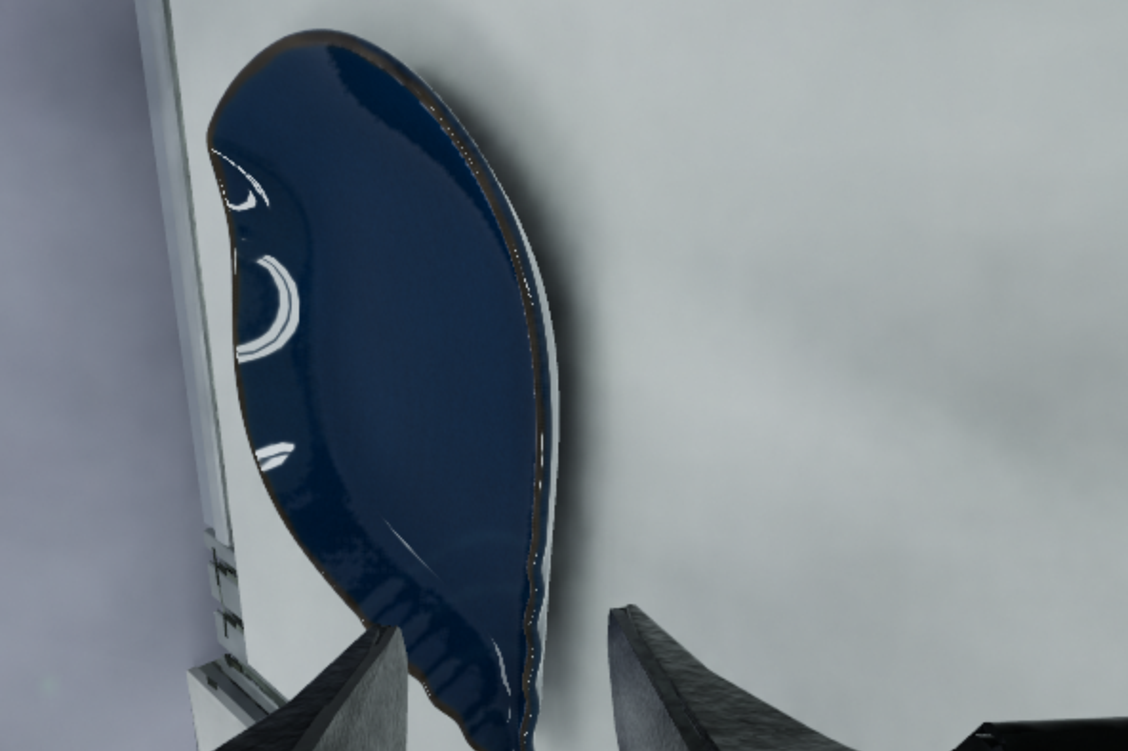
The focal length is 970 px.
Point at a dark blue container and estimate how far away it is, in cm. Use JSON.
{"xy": [418, 370], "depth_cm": 29.0}
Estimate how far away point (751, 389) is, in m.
0.213
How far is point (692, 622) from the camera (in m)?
0.246
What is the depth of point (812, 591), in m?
0.216
